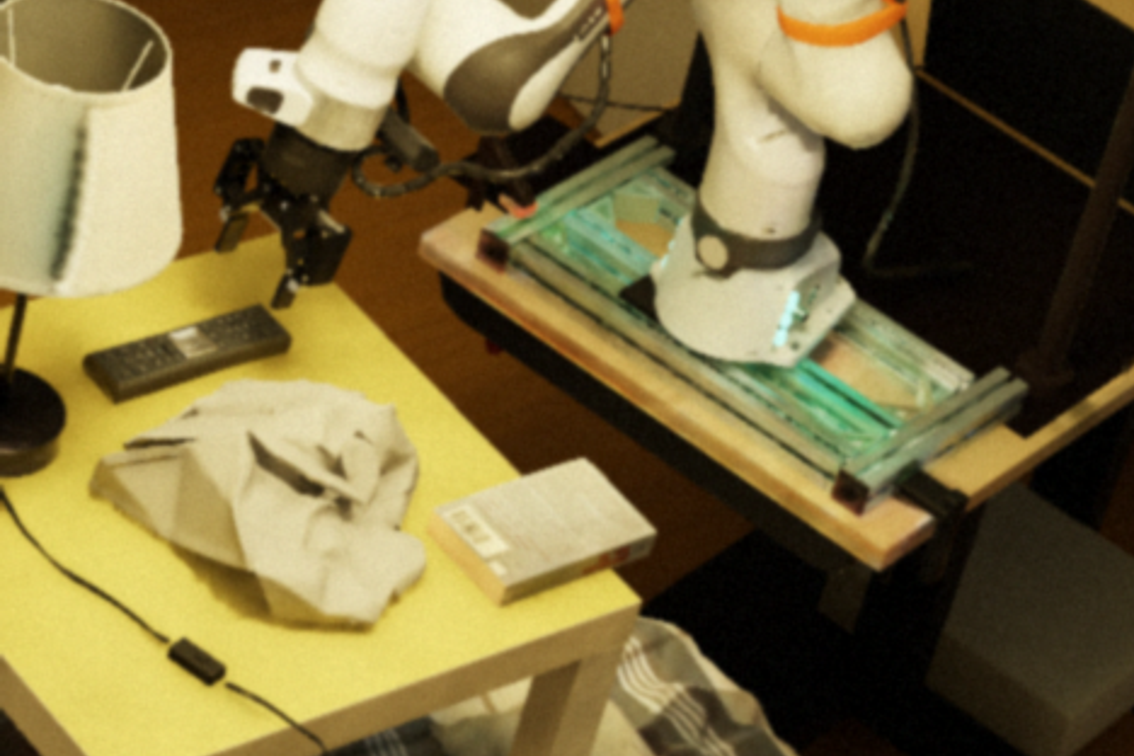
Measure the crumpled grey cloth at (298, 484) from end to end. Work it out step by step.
Physical size ≈ 26.0 cm
Endpoints: (187, 407), (424, 572)
Size in pixels = sqrt((424 - 187)^2 + (572 - 407)^2) = 289 px
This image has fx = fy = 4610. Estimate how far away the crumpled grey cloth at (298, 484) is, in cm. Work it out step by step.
Depth = focal length * physical size / size in pixels = 4610 * 26.0 / 289 = 414.7 cm
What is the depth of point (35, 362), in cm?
403.8
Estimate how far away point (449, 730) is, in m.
4.392
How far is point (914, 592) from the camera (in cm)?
535.5
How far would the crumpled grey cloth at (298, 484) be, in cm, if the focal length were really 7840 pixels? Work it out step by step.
Depth = focal length * physical size / size in pixels = 7840 * 26.0 / 289 = 705.3 cm
